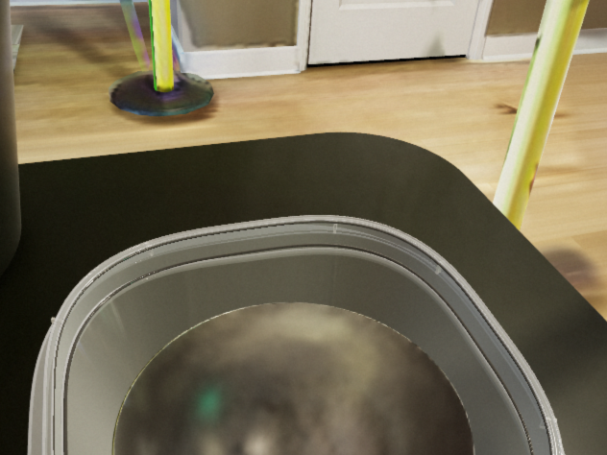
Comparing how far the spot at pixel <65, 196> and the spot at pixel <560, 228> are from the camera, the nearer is the spot at pixel <65, 196>.
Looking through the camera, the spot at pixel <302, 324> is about 0.278 m away.
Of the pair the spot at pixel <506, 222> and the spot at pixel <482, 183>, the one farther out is the spot at pixel <482, 183>.
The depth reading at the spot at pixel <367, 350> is 0.274 m.
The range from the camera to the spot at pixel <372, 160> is 0.498 m.
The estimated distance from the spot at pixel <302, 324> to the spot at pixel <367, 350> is 0.030 m.
